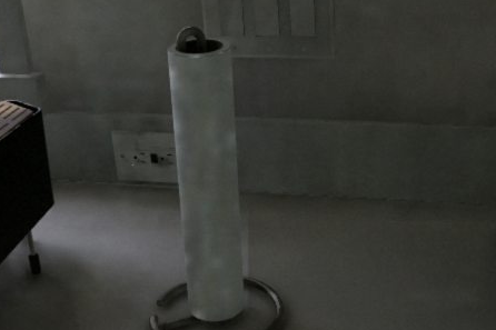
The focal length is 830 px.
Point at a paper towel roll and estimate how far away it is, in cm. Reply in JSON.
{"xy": [210, 298], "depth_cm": 83.9}
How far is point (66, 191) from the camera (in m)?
1.180
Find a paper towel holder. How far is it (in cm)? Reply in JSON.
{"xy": [274, 329], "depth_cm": 83.6}
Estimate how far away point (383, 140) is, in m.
1.064
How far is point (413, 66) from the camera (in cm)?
102.6
